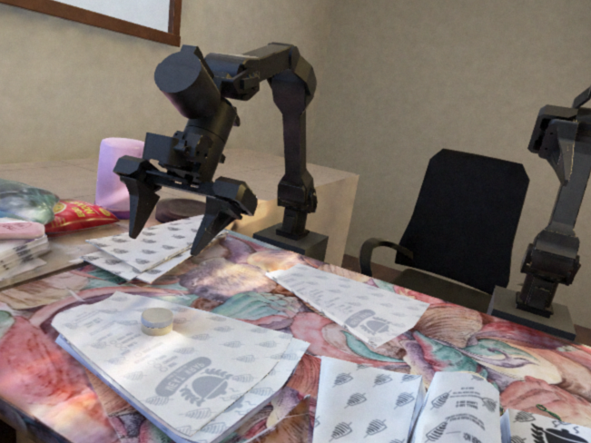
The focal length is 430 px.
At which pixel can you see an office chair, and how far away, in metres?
[449, 233], 1.735 metres

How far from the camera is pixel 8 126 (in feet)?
3.97

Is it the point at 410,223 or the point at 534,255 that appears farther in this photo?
the point at 410,223

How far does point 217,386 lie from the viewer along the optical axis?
1.512 ft

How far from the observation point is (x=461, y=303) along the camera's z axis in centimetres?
150.8

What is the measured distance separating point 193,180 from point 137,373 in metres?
0.25

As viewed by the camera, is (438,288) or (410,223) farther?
(410,223)

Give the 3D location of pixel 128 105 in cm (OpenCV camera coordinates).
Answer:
(-60.3, -41.8, 156.0)

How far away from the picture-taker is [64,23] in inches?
50.40

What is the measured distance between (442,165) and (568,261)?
1.05 meters

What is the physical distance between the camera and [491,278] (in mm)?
1635

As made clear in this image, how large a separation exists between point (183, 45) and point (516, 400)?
59.7cm

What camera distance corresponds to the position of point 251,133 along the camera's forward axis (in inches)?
92.35

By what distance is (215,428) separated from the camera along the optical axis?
40.6cm

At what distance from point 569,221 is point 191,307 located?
2.240ft

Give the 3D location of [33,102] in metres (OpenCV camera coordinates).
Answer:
(-0.760, -0.346, 1.254)

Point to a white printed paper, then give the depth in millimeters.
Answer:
(147,275), 692 millimeters

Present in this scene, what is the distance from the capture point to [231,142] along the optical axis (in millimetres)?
2192

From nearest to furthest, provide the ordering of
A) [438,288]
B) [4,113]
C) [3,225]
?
[3,225], [4,113], [438,288]
